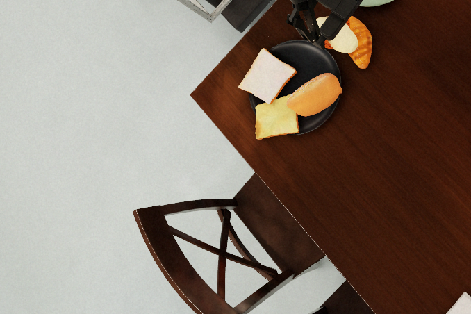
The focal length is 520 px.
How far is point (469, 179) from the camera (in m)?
1.216
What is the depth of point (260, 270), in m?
1.633
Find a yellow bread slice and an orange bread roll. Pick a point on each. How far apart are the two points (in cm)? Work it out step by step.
Yellow bread slice: pixel (284, 119), depth ≈ 137.6 cm
Orange bread roll: pixel (317, 94), depth ≈ 130.1 cm
Offset in the image plane ≈ 9.5 cm
Depth offset = 137.6 - 130.1 = 7.5 cm
Total distance = sqrt(offset in the image plane^2 + depth offset^2) = sqrt(9.5^2 + 7.5^2) = 12.1 cm
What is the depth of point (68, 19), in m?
2.699
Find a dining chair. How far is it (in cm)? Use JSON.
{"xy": [270, 229], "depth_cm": 176.7}
